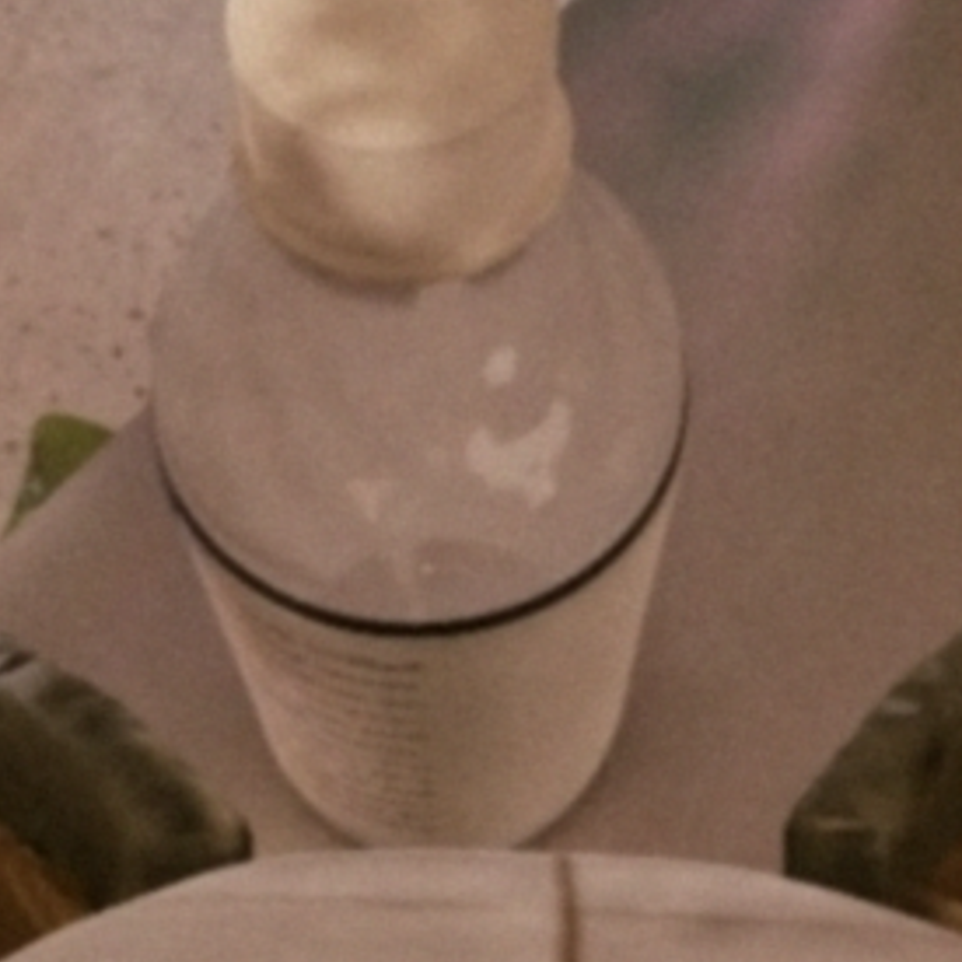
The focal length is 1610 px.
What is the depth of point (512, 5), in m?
0.136
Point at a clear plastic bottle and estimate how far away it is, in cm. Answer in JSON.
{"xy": [365, 148], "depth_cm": 13.1}
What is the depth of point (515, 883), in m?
0.084
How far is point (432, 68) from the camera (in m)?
0.133
